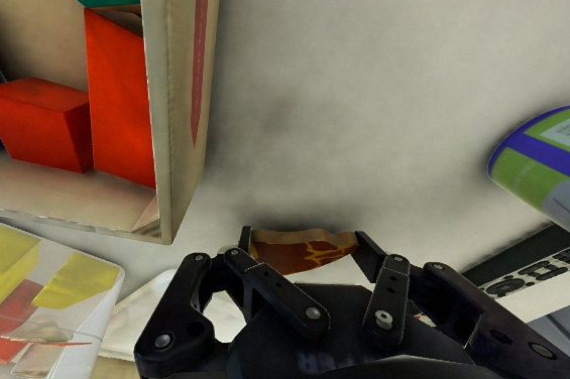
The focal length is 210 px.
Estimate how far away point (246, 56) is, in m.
0.097
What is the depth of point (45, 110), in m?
0.081
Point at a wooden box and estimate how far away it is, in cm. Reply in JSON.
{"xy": [182, 22], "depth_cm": 5.1}
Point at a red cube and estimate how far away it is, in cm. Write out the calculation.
Pixel: (47, 133)
Endpoints: (26, 161), (43, 79)
Size in pixels = √((43 − 26)² + (161 − 79)²) = 84 px
Real size ≈ 3.8 cm
Depth = focal length × real size ÷ size in pixels = 210 × 3.8 ÷ 84 = 9.5 cm
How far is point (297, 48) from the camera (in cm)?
9.5
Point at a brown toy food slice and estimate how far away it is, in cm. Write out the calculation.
Pixel: (288, 252)
Endpoints: (252, 253), (353, 251)
Size in pixels = √((353 − 252)² + (253 − 251)²) = 101 px
Real size ≈ 7.9 cm
Depth = focal length × real size ÷ size in pixels = 210 × 7.9 ÷ 101 = 16.4 cm
